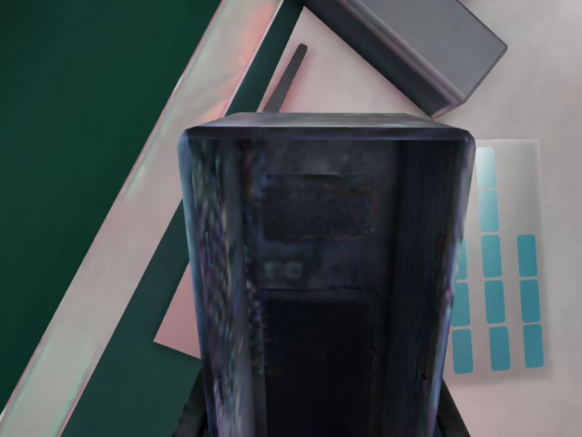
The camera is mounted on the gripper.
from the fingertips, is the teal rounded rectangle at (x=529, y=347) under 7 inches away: No.
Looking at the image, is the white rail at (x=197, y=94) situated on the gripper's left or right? left
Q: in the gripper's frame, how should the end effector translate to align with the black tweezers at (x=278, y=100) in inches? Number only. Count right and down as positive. -1.0, -3.1
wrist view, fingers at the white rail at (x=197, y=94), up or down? up
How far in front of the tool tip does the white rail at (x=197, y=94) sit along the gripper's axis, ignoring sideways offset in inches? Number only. 6.9
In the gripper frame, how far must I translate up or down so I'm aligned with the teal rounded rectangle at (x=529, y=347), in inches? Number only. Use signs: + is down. 4.0
